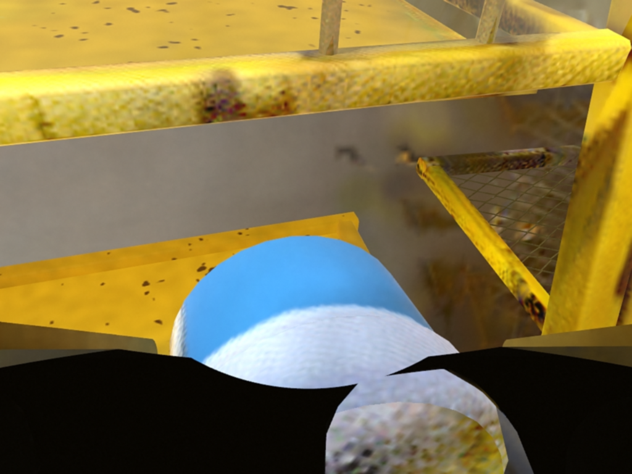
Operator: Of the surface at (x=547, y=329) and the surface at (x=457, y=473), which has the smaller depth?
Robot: surface at (x=457, y=473)
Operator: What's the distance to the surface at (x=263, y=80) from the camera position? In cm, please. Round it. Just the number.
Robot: 11
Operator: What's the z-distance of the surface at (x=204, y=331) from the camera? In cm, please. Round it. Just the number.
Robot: 9
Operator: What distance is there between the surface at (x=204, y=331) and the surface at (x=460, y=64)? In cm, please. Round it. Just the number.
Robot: 9
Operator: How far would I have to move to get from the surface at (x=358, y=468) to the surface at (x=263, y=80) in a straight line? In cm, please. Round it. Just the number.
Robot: 8
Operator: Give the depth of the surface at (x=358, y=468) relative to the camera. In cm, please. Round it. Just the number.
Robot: 7
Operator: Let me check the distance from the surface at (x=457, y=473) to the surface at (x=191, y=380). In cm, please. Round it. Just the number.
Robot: 8
